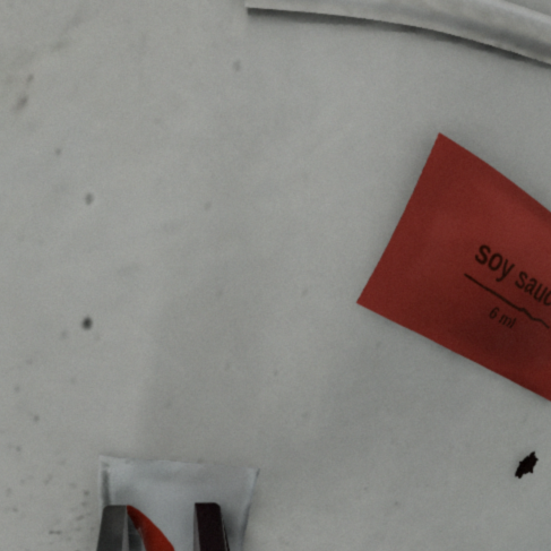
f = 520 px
1. Say the depth of the red flat packet at pixel <492, 246>.
5.1 inches.
2. How far away does the spot at pixel <14, 328> sit from the point where this was shot?
4.5 inches.
3. dist the spot at pixel <181, 161> to the red flat packet at pixel <492, 246>?
3.2 inches.
4. What's the camera's distance to the spot at pixel <181, 161>?
4.4 inches.
5. Please tell me the depth of the spot at pixel <97, 547> as seen from the camera.
4.3 inches.
